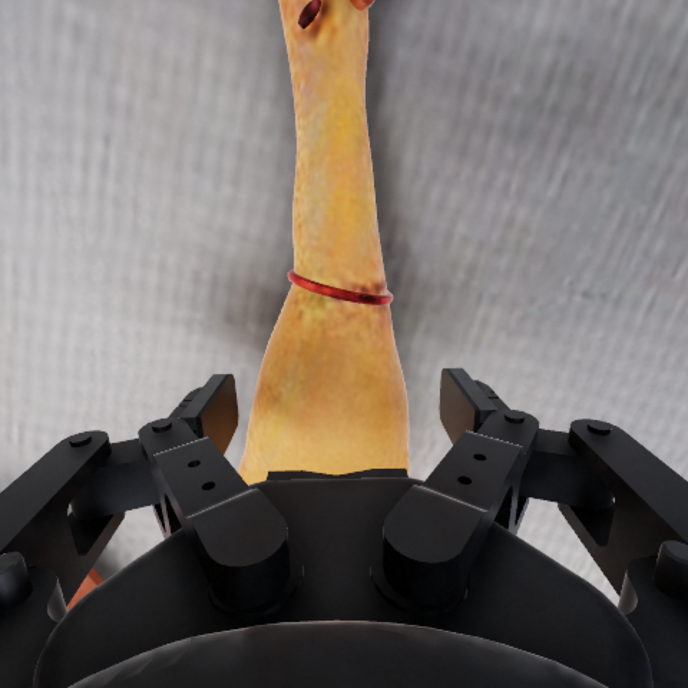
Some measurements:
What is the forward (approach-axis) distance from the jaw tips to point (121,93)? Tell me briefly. Around 3.7cm forward.
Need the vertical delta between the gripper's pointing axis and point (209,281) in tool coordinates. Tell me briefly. About 3.7cm up.
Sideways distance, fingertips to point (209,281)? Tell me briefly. Looks like 5.8cm left.
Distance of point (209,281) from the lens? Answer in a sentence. The camera is 18.1cm from point (209,281).
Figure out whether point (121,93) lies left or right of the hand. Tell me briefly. From what I can see, left.
